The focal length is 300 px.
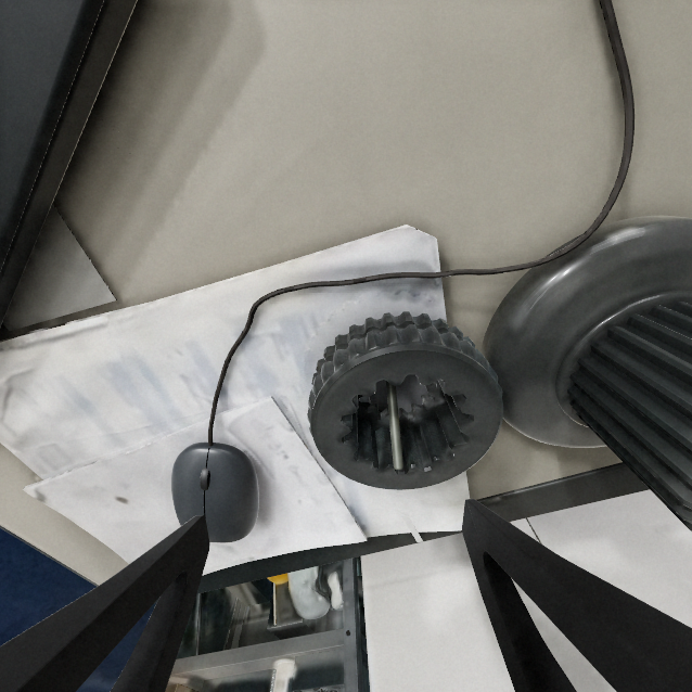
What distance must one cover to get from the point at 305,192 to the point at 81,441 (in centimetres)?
22.0

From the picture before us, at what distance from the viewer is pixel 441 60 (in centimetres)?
11.6

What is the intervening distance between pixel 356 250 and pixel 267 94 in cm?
7.0

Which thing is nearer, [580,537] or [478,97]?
[478,97]

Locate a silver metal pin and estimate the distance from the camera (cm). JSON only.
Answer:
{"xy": [393, 425], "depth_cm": 16.0}

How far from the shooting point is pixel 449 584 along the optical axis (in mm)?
638

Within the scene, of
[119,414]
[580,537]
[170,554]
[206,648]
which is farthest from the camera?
[206,648]

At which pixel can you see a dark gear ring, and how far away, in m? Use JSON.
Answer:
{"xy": [460, 436], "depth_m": 0.156}

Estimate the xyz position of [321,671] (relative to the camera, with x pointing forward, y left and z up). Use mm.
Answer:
(660, 54, -708)

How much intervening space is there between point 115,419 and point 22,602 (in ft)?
3.069

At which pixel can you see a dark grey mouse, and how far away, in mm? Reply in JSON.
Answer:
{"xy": [207, 474], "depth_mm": 187}

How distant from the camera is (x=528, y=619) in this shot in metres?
0.079

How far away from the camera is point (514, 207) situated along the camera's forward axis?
0.140 meters

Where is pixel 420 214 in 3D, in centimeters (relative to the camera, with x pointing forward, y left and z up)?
(14.2, -3.5, 6.2)

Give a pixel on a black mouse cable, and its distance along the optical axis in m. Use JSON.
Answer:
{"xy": [630, 103], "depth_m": 0.114}

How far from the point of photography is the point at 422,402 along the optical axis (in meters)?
0.187

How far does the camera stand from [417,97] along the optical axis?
0.121 m

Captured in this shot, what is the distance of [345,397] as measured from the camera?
0.139m

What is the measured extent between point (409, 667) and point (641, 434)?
720 millimetres

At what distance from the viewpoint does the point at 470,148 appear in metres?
0.129

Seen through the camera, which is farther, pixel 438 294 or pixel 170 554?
pixel 438 294
